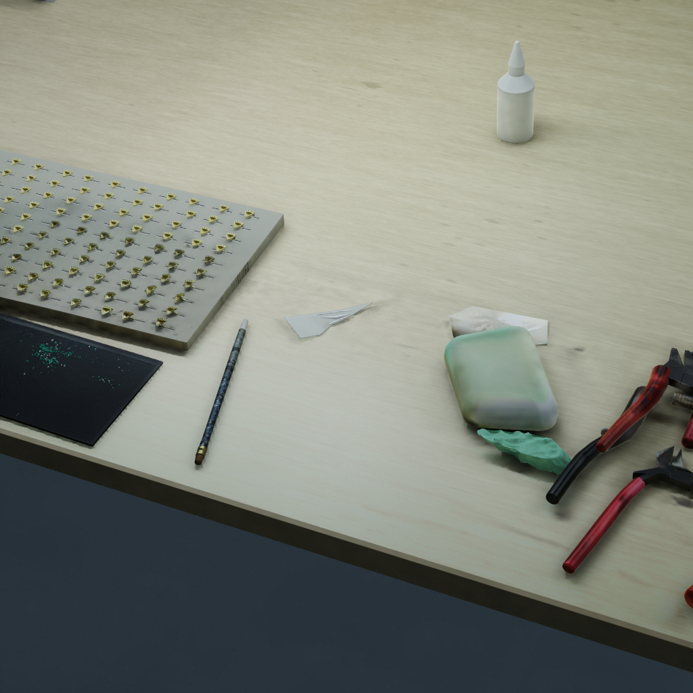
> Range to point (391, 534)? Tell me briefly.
Roughly 1.16 meters from the viewpoint.
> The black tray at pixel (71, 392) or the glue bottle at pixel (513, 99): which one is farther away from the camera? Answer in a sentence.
The farther one is the glue bottle.
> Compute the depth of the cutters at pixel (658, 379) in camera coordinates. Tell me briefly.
Around 1.24 meters.
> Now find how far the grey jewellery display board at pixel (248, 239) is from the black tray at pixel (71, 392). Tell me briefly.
About 0.23 meters apart.
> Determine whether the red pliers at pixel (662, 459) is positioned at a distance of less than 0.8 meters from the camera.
No
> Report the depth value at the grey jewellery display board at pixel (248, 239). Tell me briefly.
About 1.42 meters from the camera.
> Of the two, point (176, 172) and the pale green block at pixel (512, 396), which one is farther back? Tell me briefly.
Point (176, 172), by depth.
